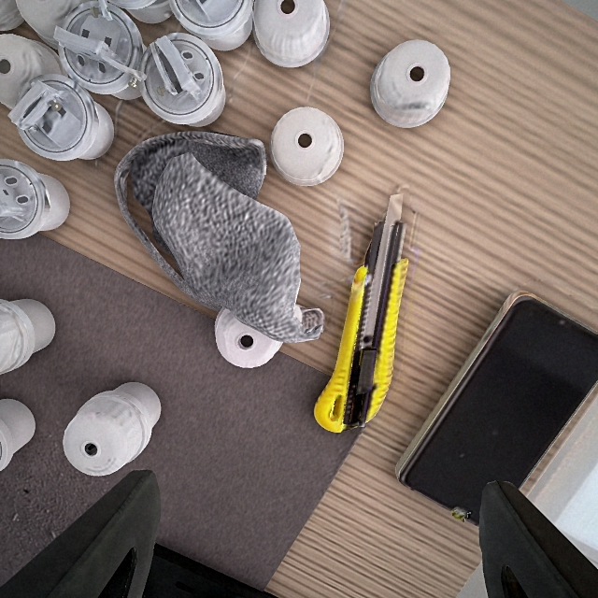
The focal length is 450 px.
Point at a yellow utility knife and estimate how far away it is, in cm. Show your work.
Location: (354, 408)
Endpoints: (340, 432), (405, 223)
Size in the image = √((405 − 340)² + (432 − 223)²) = 219 px
Real size ≈ 15.1 cm
Depth = focal length × real size / size in the image = 450 × 15.1 / 219 = 31.0 cm
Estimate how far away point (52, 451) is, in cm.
34.9
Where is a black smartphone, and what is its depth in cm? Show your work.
Location: (474, 443)
Endpoints: (441, 507), (569, 314)
Size in the image = √((569 − 441)² + (507 − 314)²) = 232 px
Real size ≈ 16.2 cm
Depth = focal length × real size / size in the image = 450 × 16.2 / 232 = 31.4 cm
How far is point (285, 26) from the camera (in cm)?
26.3
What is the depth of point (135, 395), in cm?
31.3
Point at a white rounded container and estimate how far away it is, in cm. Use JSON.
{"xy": [146, 407], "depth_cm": 31.2}
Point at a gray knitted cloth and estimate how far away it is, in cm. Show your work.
Location: (231, 271)
Endpoints: (176, 132), (245, 324)
Size in the image = √((245 − 176)² + (324 − 132)²) = 204 px
Real size ≈ 13.2 cm
Depth = focal length × real size / size in the image = 450 × 13.2 / 204 = 29.1 cm
